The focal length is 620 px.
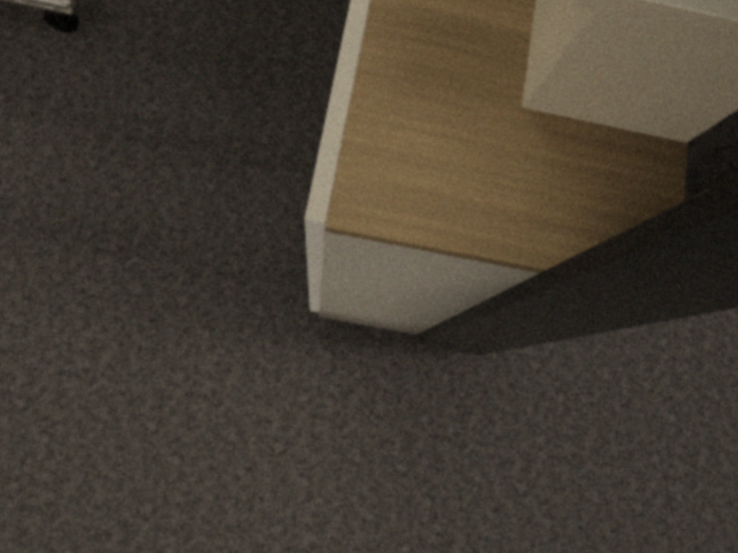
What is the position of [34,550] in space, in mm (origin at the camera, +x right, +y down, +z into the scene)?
(-390, 319, 758)

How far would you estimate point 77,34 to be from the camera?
0.87 metres

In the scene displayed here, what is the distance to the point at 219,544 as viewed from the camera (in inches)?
30.51

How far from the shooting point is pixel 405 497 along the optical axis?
0.80m

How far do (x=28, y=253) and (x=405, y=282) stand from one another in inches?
22.67

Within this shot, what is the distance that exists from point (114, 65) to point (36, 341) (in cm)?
39.0

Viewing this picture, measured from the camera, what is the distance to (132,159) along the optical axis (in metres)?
0.85

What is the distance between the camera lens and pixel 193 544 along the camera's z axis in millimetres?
773

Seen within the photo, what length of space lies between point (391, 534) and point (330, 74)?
24.85 inches

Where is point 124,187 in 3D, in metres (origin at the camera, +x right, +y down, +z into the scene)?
(-0.325, -0.124, 0.838)

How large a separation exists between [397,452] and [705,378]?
17.50 inches

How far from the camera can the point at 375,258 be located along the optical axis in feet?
1.36

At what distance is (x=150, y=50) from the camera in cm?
87.4

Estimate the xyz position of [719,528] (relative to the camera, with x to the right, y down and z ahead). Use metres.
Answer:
(0.471, 0.332, 0.827)

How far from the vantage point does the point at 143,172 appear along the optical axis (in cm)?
84.4

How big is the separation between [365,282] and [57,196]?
0.53 m

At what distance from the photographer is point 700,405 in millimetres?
853
